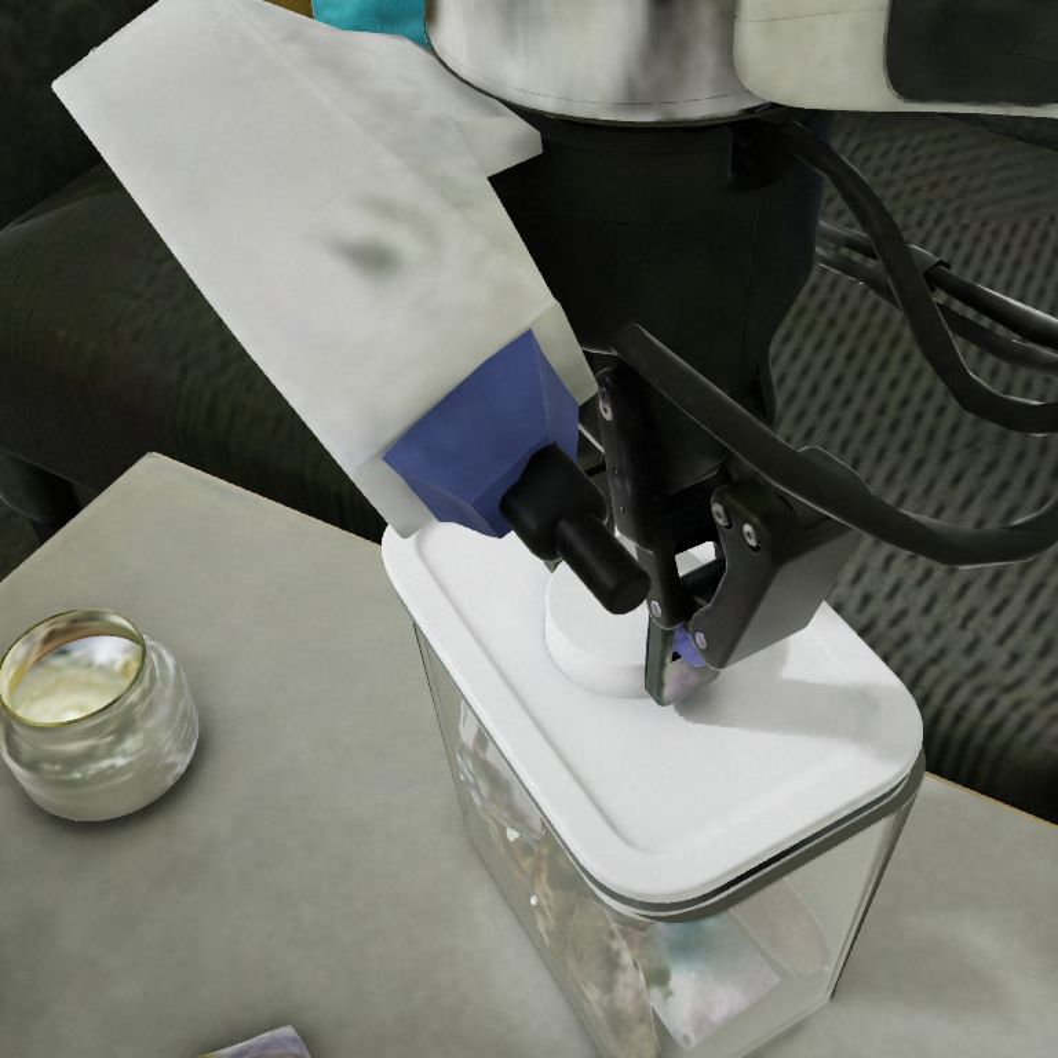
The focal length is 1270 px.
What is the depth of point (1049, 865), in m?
0.493
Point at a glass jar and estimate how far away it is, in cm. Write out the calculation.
Position in the image: (59, 730)
Edges: (99, 608), (99, 820)
Size in the image = 820 - 608 = 212 px
Real size ≈ 8.7 cm
Depth = focal length · real size / size in the image = 1270 · 8.7 / 212 = 52.1 cm
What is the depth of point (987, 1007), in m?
0.456
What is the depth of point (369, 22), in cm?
79.5
